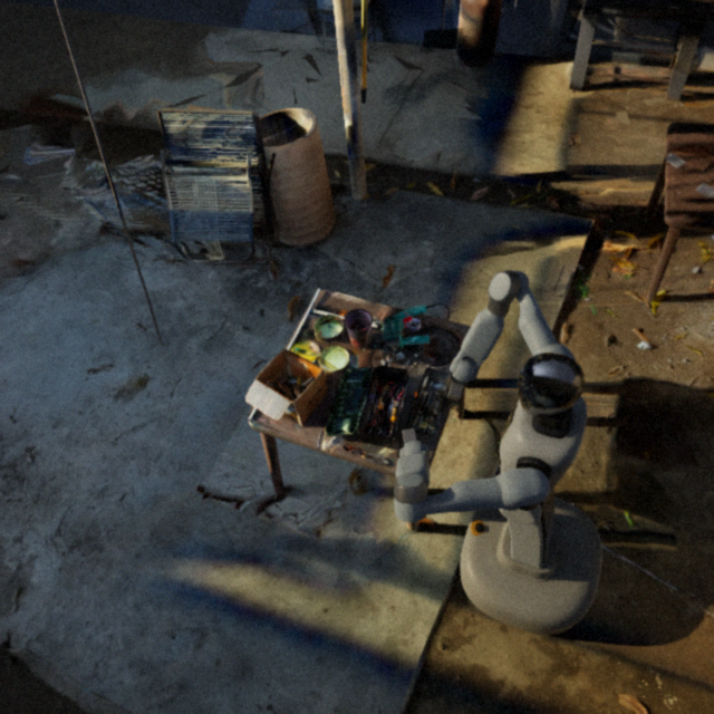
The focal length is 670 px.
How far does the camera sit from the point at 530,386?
181.6cm

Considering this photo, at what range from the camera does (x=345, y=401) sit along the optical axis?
272.2 centimetres

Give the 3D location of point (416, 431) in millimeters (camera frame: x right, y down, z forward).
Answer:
(233, 289, 2614)

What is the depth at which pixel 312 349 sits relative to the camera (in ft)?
9.551

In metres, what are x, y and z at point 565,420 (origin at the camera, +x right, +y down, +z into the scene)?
(0.593, 0.180, 1.910)

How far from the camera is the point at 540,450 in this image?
1939 mm

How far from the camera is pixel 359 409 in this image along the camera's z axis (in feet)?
8.662

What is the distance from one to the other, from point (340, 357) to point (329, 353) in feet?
0.181

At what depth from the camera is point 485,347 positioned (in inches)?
92.43

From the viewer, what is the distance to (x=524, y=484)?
6.191ft

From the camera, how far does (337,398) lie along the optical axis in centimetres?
273.1

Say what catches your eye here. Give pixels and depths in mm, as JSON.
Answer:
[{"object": "open brown box", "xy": [275, 405], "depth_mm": 2554}, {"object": "open toolbox", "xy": [389, 382], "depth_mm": 2767}, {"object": "pale yellow lid", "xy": [340, 358], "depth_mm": 2873}, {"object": "shallow round tin", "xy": [338, 325], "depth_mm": 2980}, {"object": "teal electric drill", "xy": [393, 338], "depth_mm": 2843}]

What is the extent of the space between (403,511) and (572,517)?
1303 millimetres

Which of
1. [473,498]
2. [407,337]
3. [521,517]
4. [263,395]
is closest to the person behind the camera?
[473,498]

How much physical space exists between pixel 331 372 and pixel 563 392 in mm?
1243

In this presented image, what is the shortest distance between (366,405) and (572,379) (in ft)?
3.355

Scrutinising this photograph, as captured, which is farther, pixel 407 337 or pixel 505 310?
pixel 407 337

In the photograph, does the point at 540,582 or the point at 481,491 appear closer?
the point at 481,491
